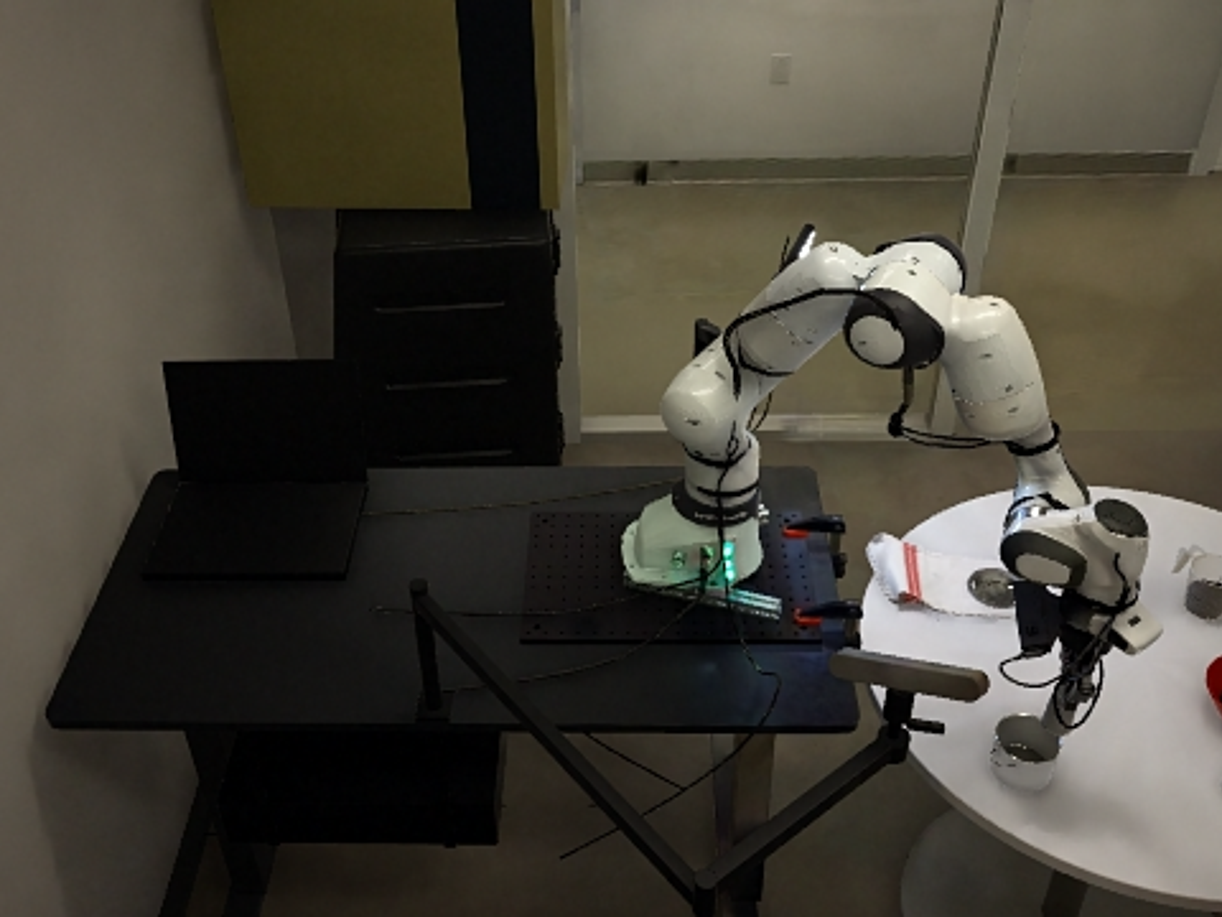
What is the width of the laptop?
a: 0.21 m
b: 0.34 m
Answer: b
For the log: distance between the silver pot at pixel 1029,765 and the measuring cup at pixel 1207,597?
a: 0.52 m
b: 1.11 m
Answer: a
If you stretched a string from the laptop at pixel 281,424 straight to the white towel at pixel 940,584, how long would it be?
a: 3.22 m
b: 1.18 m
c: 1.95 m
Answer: b
